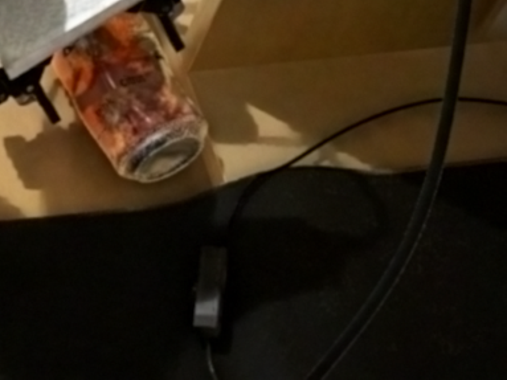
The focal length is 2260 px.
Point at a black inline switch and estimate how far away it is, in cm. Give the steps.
Location: (204, 302)
Edges: (203, 337), (212, 246)
Size in pixels = sqrt((212 - 203)^2 + (337 - 246)^2) = 91 px
True size ≈ 5.8 cm
Distance = focal length * true size / size in pixels = 2260 * 5.8 / 91 = 144.0 cm
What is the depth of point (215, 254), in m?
1.416
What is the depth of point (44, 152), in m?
1.472
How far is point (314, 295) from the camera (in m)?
1.422
